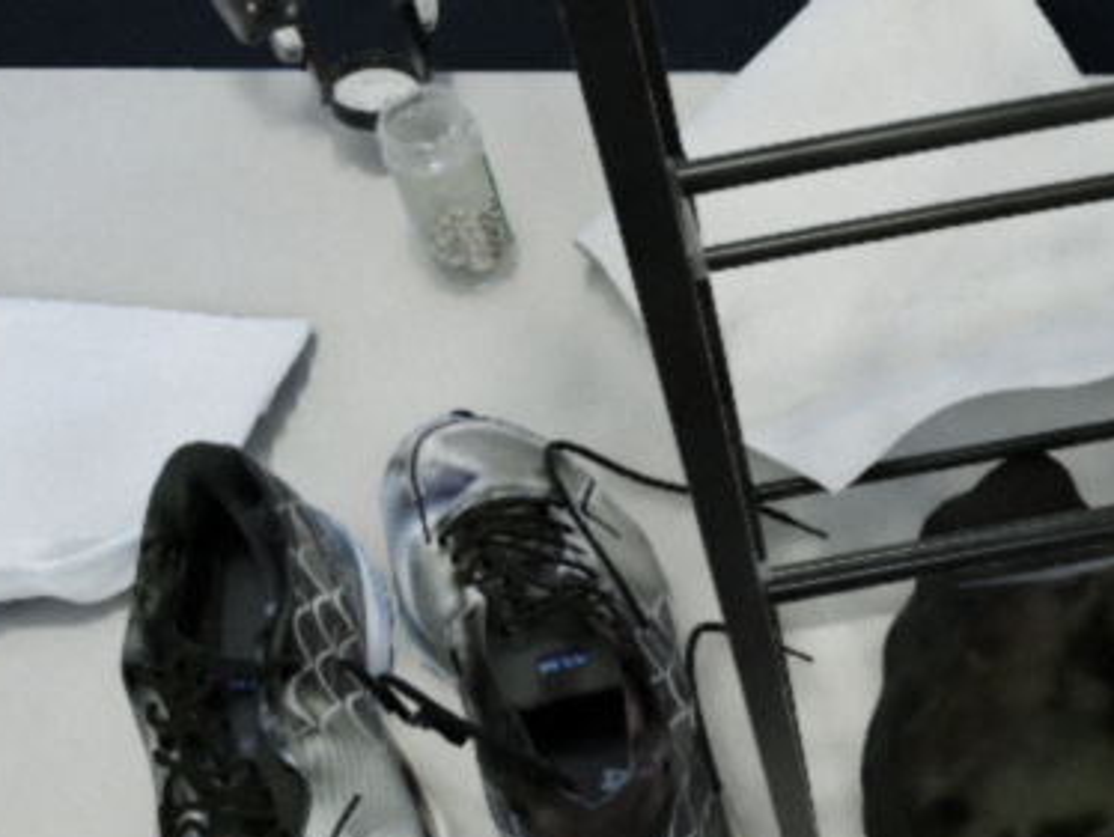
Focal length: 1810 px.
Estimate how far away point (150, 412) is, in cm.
89.8
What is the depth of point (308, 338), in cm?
92.2
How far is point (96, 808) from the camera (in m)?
0.785
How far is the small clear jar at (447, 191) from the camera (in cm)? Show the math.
True span ~ 10.5 cm
Opposite edges: (413, 89), (479, 288)
Span in pixels = sqrt((479 - 413)**2 + (288 - 89)**2) = 210 px
Distance = focal length * true span / span in pixels = 1810 * 10.5 / 210 = 90.5 cm
